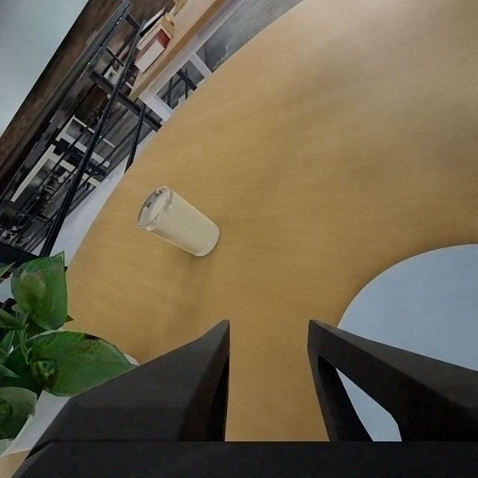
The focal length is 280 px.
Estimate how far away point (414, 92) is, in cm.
26.4
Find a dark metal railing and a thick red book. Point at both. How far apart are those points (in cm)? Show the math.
Dark metal railing: pixel (49, 108), depth ≈ 119.0 cm
Thick red book: pixel (159, 39), depth ≈ 121.5 cm
Gap across the image ≈ 54.5 cm
Depth gap = 121.5 - 119.0 = 2.5 cm
Straight-line distance = sqrt(gap across the image^2 + depth gap^2) = sqrt(54.5^2 + 2.5^2) = 54.6 cm
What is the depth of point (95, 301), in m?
0.514
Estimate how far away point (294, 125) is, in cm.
36.3
